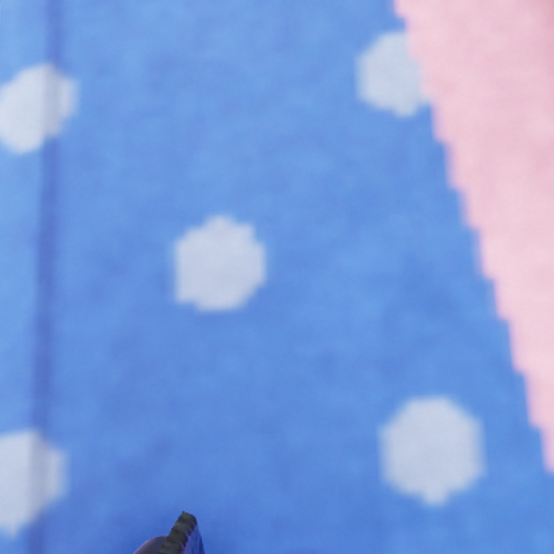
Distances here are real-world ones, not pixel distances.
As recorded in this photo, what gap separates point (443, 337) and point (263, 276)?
0.02m

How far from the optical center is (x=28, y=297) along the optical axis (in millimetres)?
113

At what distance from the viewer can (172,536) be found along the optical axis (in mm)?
88

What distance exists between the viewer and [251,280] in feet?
0.36

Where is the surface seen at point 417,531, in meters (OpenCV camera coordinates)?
(0.012, 0.021, 0.101)

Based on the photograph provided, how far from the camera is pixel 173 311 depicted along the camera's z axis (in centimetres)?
11.0

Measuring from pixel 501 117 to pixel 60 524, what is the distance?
0.05 m

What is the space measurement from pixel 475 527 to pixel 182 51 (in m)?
0.05

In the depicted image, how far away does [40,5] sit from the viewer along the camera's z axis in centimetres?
12.4

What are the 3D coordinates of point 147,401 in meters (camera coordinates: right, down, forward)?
(-0.011, 0.011, 0.108)

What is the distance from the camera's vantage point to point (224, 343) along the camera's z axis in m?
0.11

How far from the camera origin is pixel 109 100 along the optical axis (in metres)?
0.12

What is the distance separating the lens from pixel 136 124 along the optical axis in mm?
117

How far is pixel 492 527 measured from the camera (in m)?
0.10

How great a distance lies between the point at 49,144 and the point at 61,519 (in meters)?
0.04

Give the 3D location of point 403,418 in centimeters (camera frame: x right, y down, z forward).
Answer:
(1.1, 1.2, 10.4)

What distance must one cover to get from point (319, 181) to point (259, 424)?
0.02 meters

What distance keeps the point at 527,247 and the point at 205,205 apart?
30 millimetres
